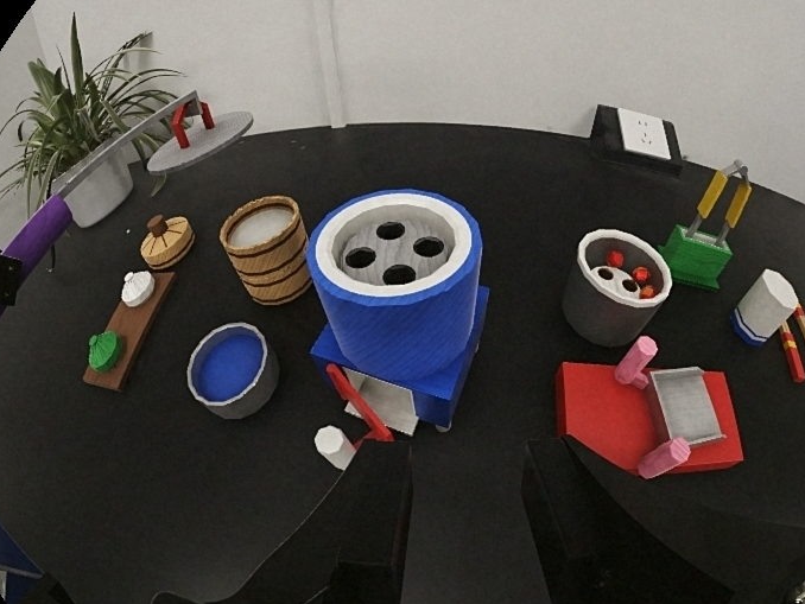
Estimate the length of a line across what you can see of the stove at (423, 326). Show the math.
True span ≈ 10.0 cm
Edges: (321, 331), (483, 324)
Span in pixels = √((483 − 321)² + (331 − 324)²) = 162 px
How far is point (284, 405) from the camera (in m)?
0.251
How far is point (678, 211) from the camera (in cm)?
41.8
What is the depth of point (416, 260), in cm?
16.9
